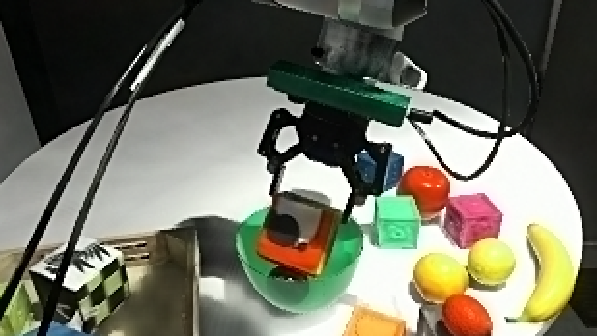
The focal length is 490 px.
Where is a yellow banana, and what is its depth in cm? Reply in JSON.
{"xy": [551, 255], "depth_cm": 59.3}
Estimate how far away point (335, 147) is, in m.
0.546
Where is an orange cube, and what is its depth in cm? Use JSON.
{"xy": [373, 331], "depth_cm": 49.2}
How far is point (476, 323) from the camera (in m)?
0.449
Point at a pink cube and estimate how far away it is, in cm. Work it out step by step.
Location: (468, 213)
Endpoints: (444, 221), (501, 221)
Apparent size = 501 - 444 = 57 px
Physical size: about 7.5 cm
Depth = focal length * physical size / apparent size = 490 * 7.5 / 57 = 64.5 cm
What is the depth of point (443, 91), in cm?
149.3
